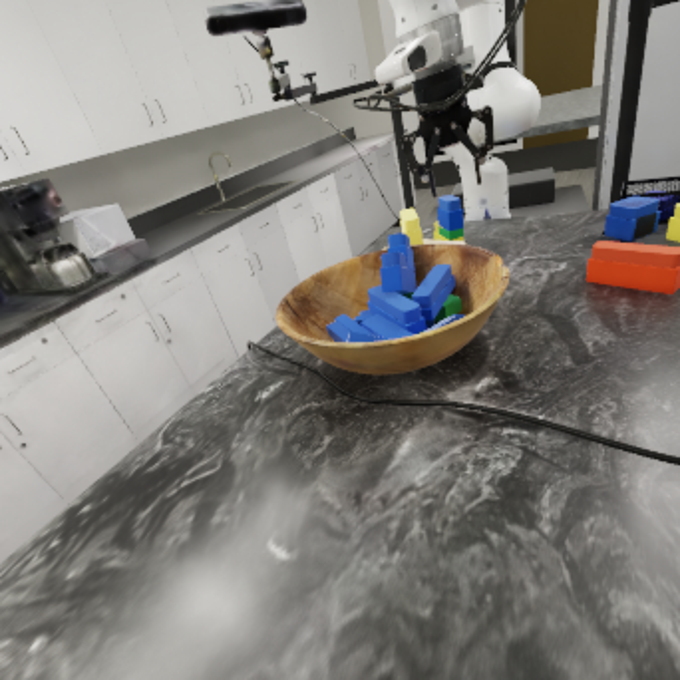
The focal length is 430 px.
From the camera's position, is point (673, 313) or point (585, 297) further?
point (585, 297)

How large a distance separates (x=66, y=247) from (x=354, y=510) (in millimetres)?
2131

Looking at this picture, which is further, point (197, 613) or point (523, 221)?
point (523, 221)

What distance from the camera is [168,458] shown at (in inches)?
22.28

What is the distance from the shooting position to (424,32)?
627mm

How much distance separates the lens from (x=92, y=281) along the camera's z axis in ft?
6.921

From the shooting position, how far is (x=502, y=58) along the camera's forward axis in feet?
3.292

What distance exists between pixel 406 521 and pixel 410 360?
21.6 centimetres

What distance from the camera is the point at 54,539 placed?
0.483 metres

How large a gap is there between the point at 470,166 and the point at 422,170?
410 millimetres

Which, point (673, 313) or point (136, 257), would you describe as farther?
point (136, 257)

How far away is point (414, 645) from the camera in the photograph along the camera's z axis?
28.7 cm

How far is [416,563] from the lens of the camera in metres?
0.343

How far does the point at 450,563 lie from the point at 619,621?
124 mm

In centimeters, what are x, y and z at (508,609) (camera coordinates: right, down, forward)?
(12.8, 20.6, 29.2)

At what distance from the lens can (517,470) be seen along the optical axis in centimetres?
40.4

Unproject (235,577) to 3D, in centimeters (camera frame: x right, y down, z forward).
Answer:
(-9.5, 22.5, 37.7)
